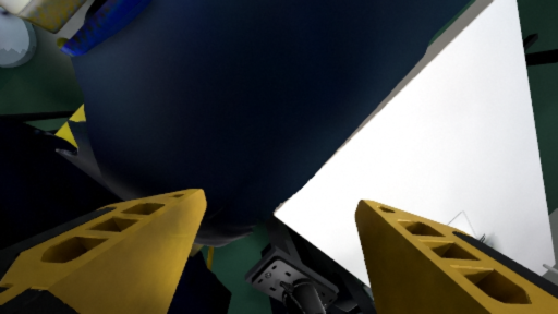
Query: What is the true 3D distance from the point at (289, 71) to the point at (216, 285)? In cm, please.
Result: About 62.8 cm, straight-line.
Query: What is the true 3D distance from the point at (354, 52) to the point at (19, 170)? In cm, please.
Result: About 57.9 cm, straight-line.
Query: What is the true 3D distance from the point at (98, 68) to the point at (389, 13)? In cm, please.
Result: About 38.9 cm, straight-line.
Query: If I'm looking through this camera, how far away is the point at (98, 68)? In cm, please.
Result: Depth: 22.1 cm.
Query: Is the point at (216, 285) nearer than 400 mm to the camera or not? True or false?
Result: false
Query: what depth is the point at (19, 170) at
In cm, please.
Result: Maybe 30.5 cm.
